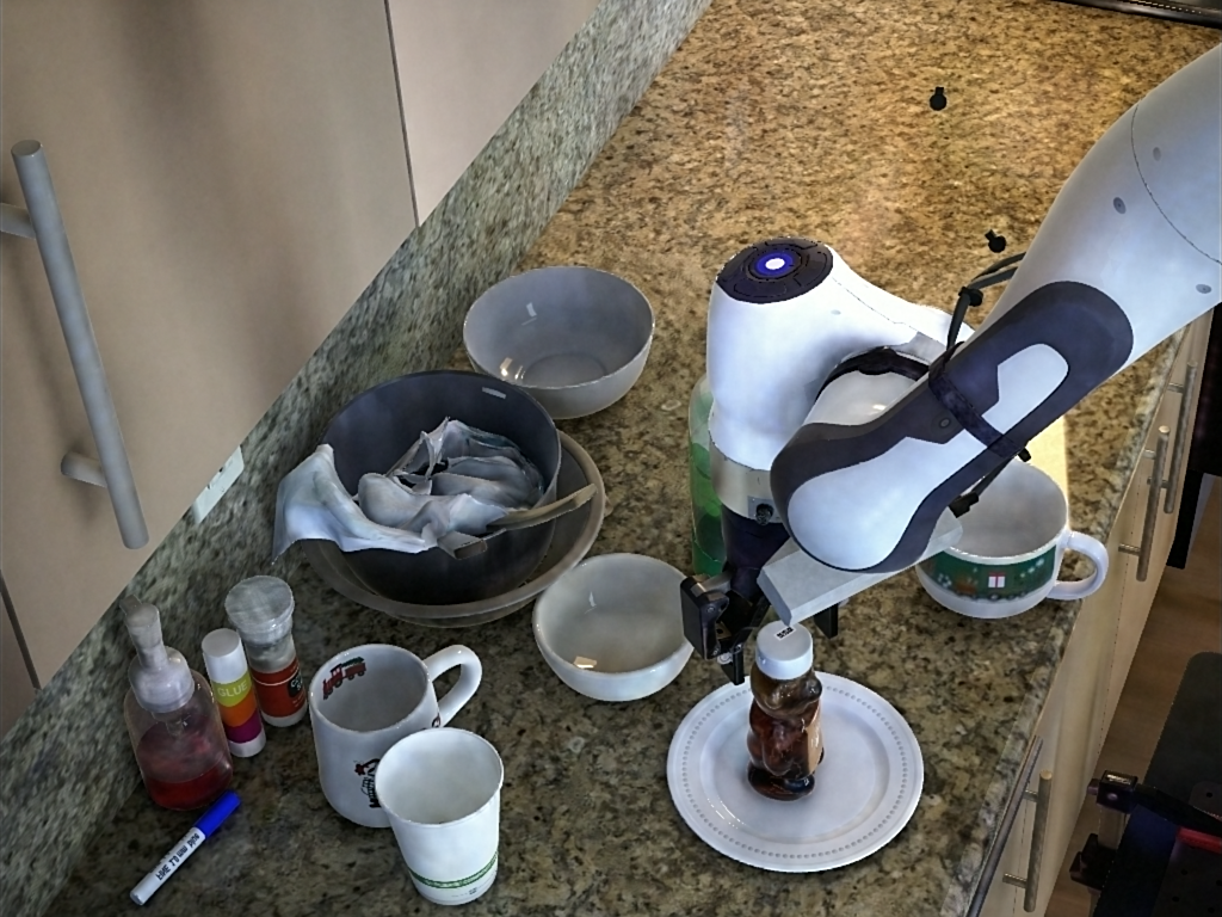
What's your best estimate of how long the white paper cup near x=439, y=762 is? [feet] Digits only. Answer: 0.4
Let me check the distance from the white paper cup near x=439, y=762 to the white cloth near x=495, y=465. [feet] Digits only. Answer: 1.0
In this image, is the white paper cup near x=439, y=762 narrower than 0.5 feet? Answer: Yes.
